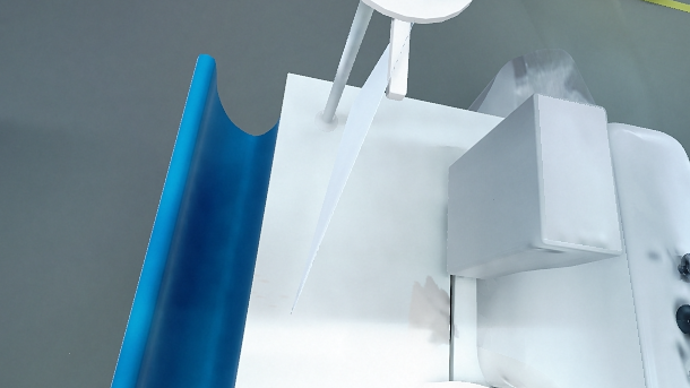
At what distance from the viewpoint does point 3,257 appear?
3.633ft

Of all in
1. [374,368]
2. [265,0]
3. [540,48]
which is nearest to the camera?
[374,368]

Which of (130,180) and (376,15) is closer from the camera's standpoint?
(130,180)

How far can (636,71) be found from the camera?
181.7 cm

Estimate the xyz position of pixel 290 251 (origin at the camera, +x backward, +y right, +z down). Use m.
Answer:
(-0.496, -0.065, 0.068)

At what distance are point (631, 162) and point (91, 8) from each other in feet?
5.230

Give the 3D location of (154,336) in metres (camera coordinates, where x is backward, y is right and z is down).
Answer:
(-0.482, -0.218, 0.163)

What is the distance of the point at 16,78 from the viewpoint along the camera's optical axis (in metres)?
1.261

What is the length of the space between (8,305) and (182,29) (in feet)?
3.156

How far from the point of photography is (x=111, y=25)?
137.8cm

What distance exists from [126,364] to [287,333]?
16.4 centimetres

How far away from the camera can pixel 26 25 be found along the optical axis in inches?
51.94

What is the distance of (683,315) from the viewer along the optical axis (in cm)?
32.7

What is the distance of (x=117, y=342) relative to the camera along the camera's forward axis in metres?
1.100

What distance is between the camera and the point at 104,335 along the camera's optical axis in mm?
1099

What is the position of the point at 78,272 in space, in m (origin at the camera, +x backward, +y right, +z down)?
(-1.132, -0.715, 0.209)

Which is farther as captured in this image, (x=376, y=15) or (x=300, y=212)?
(x=376, y=15)

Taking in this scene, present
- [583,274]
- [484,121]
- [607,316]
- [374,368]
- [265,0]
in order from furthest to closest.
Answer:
[265,0] > [484,121] > [374,368] > [583,274] > [607,316]

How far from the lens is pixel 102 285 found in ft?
3.720

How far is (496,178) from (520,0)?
1.720m

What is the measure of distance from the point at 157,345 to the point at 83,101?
1061 mm

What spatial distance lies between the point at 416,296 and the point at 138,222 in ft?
3.180
